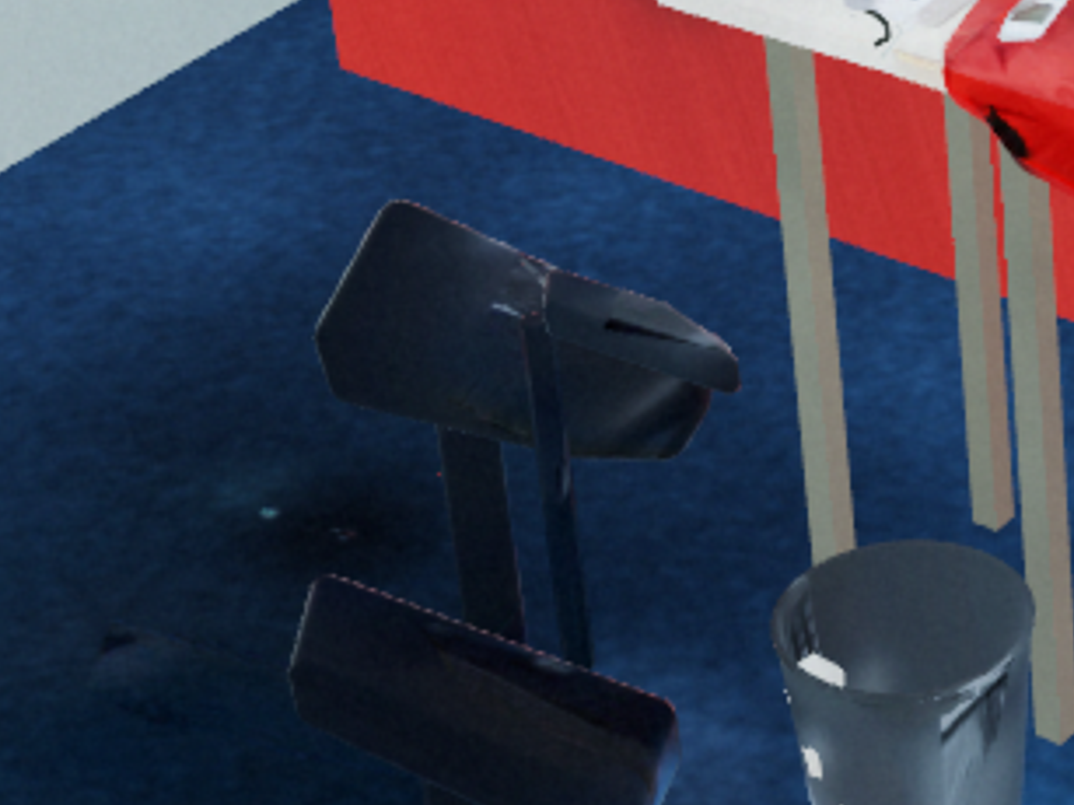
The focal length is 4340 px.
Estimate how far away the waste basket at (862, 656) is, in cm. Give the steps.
Actual span ≈ 21.0 cm
Opposite edges: (788, 687), (1027, 687)
Apparent span = 1027 − 788 = 239 px
Depth = focal length × actual span ÷ apparent span = 4340 × 21.0 ÷ 239 = 381.3 cm
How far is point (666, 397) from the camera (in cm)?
390.0
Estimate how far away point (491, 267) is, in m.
4.038
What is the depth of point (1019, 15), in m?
3.672
